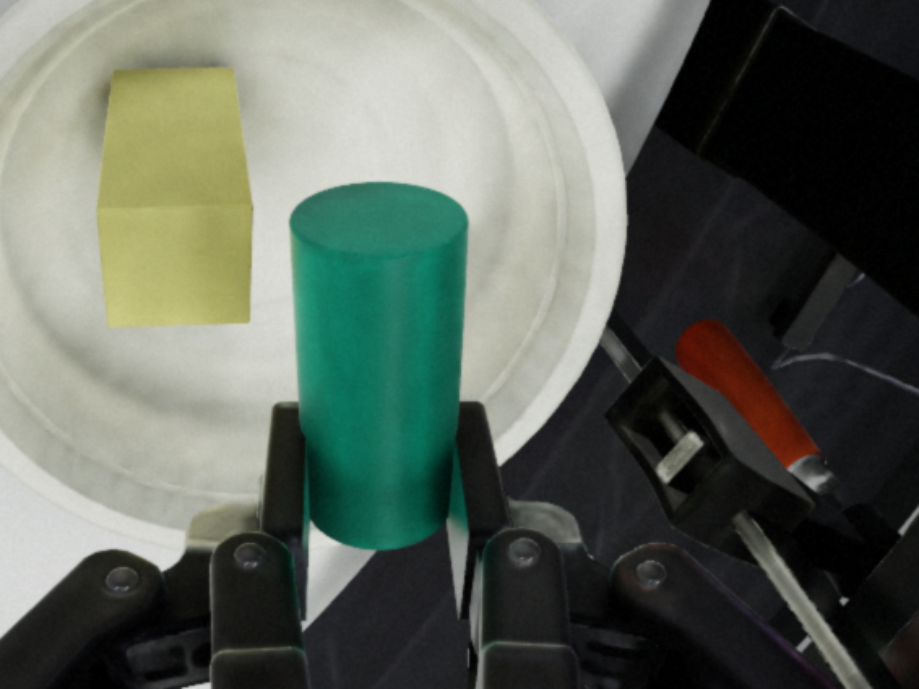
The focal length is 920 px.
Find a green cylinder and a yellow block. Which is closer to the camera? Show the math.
Green cylinder: pixel (367, 486), depth ≈ 15.0 cm
Yellow block: pixel (159, 176), depth ≈ 17.5 cm
Compare the depths: 15.0 < 17.5
Closer: green cylinder
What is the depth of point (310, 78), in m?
0.226
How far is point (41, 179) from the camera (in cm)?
21.5
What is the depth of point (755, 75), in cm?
36.1
